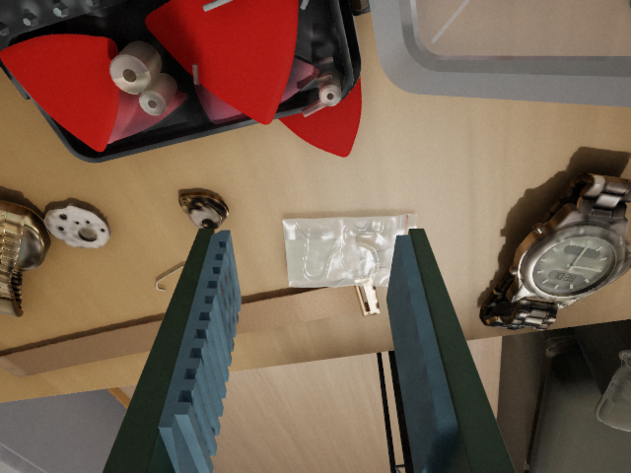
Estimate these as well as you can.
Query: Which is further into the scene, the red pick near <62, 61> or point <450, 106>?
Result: point <450, 106>
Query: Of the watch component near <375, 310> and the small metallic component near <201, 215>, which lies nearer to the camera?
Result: small metallic component
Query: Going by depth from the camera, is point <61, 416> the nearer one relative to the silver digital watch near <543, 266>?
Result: nope
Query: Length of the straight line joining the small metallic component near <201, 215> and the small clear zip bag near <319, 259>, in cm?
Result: 5.7
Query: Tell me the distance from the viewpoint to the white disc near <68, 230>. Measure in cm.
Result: 19.7
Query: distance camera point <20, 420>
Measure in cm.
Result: 139.2
